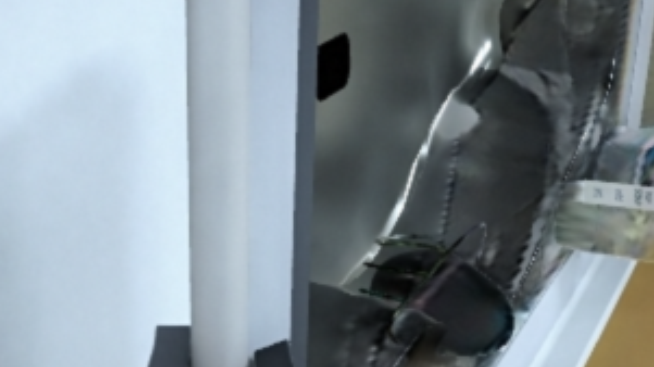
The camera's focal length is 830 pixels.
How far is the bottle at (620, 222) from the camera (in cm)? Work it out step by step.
Real size ≈ 8.4 cm
Opposite edges: (617, 256), (624, 185)
Size in pixels = √((624 - 617)² + (256 - 185)²) = 71 px
Distance from the camera = focal length · real size / size in pixels = 830 · 8.4 / 71 = 98.2 cm
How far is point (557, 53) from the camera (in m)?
1.070
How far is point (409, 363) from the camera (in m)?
0.664
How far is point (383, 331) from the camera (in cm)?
68.0
